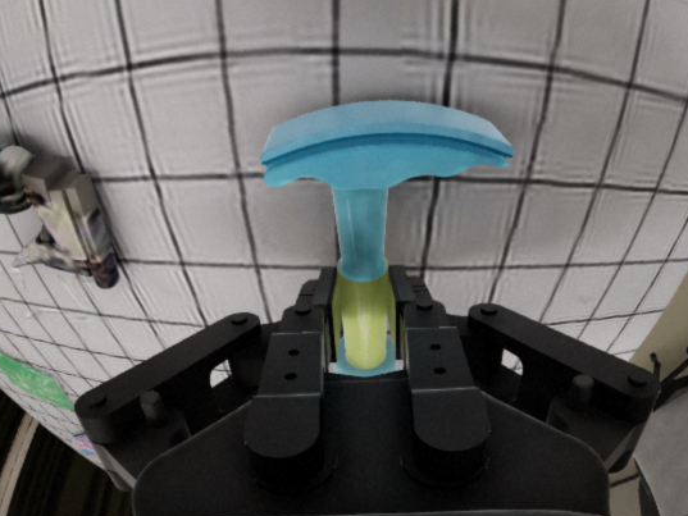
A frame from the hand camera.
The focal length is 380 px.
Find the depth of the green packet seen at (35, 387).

Approx. 30 cm.

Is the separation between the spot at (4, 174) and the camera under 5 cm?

No.

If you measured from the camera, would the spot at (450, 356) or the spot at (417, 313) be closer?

The spot at (450, 356).

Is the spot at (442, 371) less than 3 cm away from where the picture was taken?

No.

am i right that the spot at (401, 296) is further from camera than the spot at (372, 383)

Yes.

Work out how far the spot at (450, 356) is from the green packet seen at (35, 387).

Approx. 43 cm.

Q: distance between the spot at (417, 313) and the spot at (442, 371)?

Approx. 3 cm.

